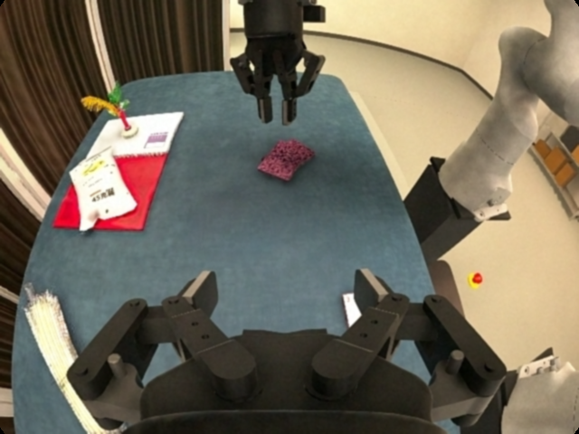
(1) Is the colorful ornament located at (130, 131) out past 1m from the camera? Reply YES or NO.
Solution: NO
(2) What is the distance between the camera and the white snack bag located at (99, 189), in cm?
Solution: Looks like 34cm.
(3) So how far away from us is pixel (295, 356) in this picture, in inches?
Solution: The depth is 3in.
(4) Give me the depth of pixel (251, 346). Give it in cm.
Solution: Roughly 7cm from the viewpoint.
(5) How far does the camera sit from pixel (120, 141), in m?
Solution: It's roughly 0.44m from the lens.
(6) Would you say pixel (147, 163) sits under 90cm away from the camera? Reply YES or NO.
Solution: YES
